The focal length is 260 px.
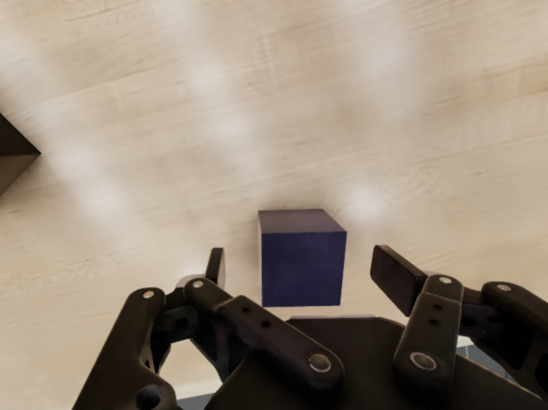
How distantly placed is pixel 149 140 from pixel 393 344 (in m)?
0.18

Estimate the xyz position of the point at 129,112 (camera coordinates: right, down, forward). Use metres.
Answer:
(-0.100, -0.062, 0.170)

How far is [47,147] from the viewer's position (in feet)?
0.55

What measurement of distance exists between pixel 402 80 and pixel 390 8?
42 millimetres

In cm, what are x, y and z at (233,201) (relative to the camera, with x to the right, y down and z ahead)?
(-3.3, -0.1, 19.3)

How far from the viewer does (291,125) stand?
0.608 feet

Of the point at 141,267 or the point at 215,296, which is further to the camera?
the point at 141,267

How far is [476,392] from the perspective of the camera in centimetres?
6.7

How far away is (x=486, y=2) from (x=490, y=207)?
134mm

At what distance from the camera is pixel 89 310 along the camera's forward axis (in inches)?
7.93

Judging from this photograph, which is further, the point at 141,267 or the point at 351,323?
the point at 141,267

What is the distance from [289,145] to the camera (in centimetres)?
18.8

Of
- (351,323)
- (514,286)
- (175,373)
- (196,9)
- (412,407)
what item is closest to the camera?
(412,407)

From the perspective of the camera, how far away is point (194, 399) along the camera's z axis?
149.0 cm

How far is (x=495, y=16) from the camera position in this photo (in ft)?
0.61

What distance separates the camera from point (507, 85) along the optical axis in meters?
0.20

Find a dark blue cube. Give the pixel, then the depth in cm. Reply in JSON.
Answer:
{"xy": [309, 264], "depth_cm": 15.7}

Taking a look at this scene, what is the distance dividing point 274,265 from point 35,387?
27.5cm
